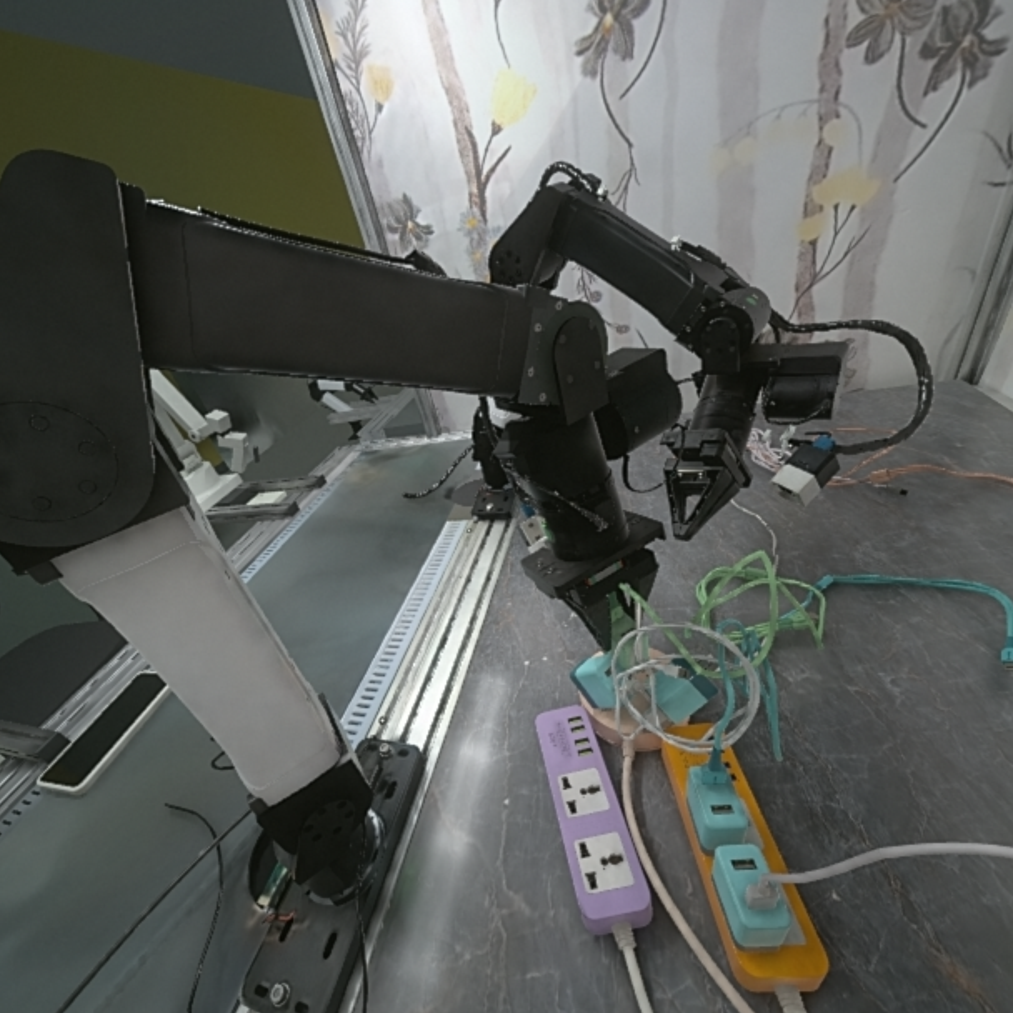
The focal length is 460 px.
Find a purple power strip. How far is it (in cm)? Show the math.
Pixel: (598, 875)
Edge pixels: (563, 836), (624, 821)
Size in the image = √((624 − 563)² + (836 − 821)²) = 63 px
Physical size ≈ 4.7 cm
Distance from the camera = focal length × physical size / size in the image = 460 × 4.7 / 63 = 34.3 cm
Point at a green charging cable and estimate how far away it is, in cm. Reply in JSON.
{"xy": [772, 580], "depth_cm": 29.2}
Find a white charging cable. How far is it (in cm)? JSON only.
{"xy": [800, 878], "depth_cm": 22.2}
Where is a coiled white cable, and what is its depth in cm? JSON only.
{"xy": [755, 695], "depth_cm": 29.8}
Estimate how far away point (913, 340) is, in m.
0.416
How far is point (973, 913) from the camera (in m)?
0.284
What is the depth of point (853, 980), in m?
0.274
